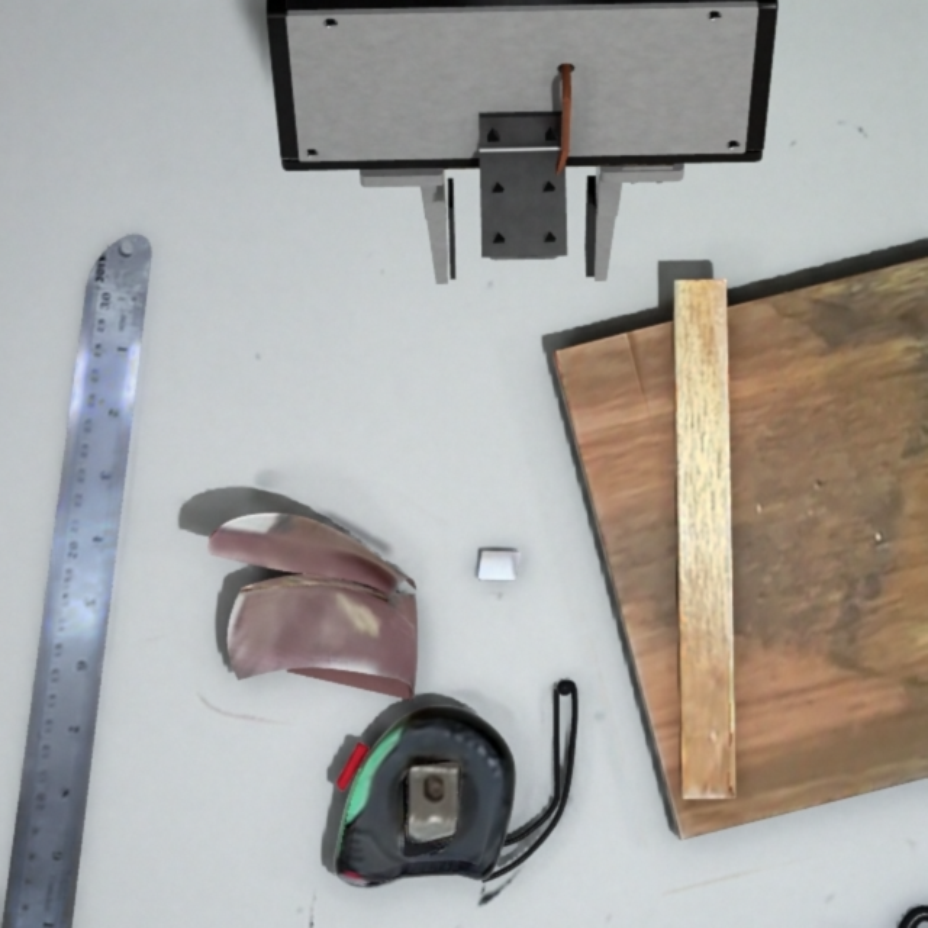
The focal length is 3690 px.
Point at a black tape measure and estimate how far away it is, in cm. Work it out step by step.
Location: (447, 764)
Edge pixels: (440, 705), (475, 879)
Span in the image = √((475 − 440)² + (879 − 705)²) = 177 px
True span ≈ 6.8 cm
Distance = focal length × true span ÷ span in the image = 3690 × 6.8 ÷ 177 = 141.8 cm
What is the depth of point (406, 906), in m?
1.43
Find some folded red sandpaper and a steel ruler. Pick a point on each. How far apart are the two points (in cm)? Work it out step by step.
Folded red sandpaper: at (383, 627), depth ≈ 141.8 cm
Steel ruler: at (60, 753), depth ≈ 143.9 cm
Gap across the image ≈ 13.6 cm
Depth gap = 143.9 − 141.8 = 2.1 cm
Distance = √(gap across the image² + depth gap²) = √(13.6² + 2.1²) = 13.8 cm
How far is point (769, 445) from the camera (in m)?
1.43
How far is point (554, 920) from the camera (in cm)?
143.3
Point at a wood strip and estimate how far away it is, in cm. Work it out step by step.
Location: (699, 464)
Edge pixels: (699, 280), (709, 798)
Span in the image = √((709 − 699)² + (798 − 280)²) = 518 px
True span ≈ 20.0 cm
Distance = focal length × true span ÷ span in the image = 3690 × 20.0 ÷ 518 = 142.5 cm
